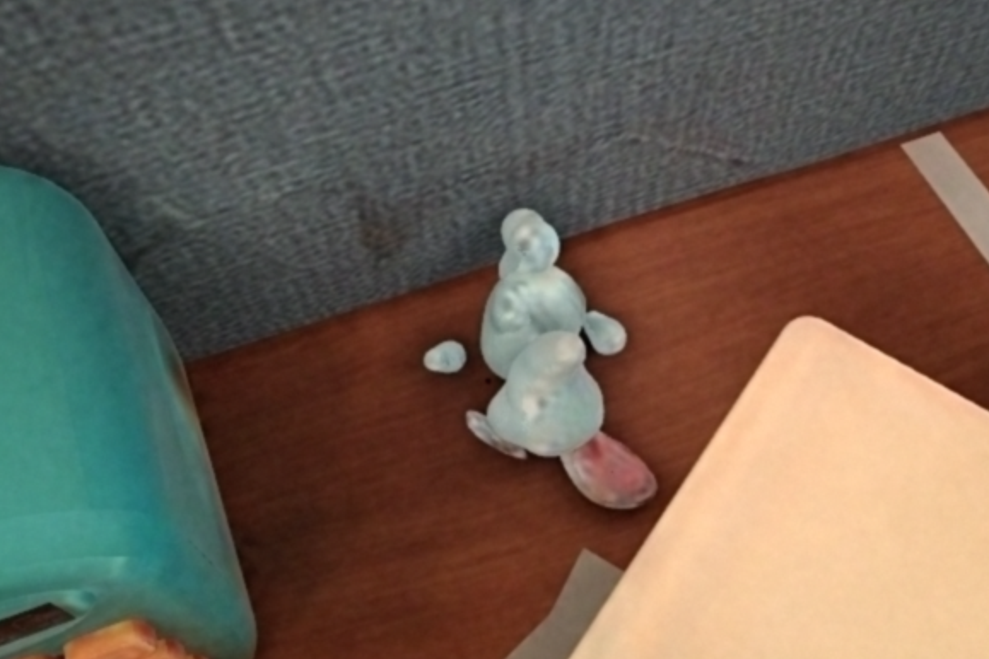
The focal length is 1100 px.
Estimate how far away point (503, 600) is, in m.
0.341
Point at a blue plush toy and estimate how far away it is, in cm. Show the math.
Position in the image: (540, 384)
Endpoints: (512, 212), (565, 470)
Size in pixels = √((565 − 512)² + (470 − 212)²) = 263 px
Actual size ≈ 8.6 cm
Distance = focal length × actual size ÷ size in pixels = 1100 × 8.6 ÷ 263 = 36.0 cm
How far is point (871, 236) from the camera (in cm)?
39.3
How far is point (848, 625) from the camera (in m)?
0.234
